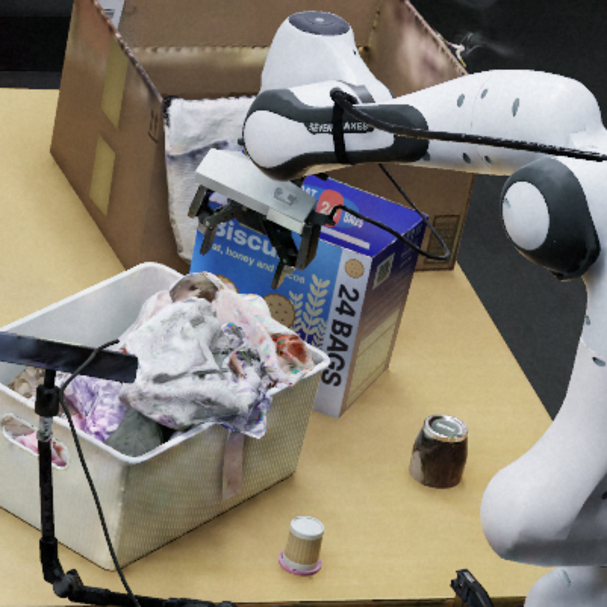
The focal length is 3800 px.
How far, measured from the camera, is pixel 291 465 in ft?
15.109

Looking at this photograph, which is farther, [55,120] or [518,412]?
[55,120]

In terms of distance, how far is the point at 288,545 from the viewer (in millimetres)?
4431

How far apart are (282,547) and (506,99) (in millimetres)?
812

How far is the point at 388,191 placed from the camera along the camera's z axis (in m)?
5.037

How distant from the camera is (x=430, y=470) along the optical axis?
4644 millimetres

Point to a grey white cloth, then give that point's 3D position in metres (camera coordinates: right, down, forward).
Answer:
(168, 397), at (-0.155, 0.108, 4.359)

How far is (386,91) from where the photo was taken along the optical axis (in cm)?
414.0

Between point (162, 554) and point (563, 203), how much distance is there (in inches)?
34.28

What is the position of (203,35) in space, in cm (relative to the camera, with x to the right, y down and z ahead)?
(-13.8, -36.9, 522.6)

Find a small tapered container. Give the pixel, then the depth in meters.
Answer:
[300,538], 4.415 meters

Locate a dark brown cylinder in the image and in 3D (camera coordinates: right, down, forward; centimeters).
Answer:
[435, 459], at (16.1, 19.0, 463.7)

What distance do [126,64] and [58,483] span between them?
2.534 ft

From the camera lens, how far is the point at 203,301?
4.441 metres

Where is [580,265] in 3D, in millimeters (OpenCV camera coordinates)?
(277, -38, 3797)

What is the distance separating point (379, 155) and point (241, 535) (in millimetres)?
688

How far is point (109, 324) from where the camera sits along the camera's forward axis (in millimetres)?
4662

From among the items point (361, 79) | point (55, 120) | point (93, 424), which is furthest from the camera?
point (55, 120)

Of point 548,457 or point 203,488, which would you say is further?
point 203,488

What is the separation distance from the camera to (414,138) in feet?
12.939
